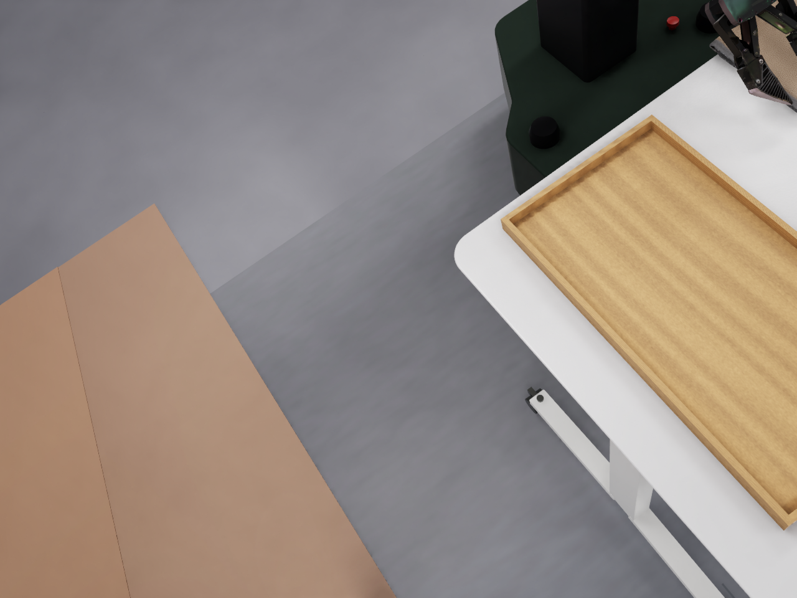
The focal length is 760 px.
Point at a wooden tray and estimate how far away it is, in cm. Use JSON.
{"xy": [643, 126], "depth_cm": 104.8}
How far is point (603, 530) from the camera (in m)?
1.583
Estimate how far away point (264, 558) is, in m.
1.712
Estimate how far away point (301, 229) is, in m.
2.122
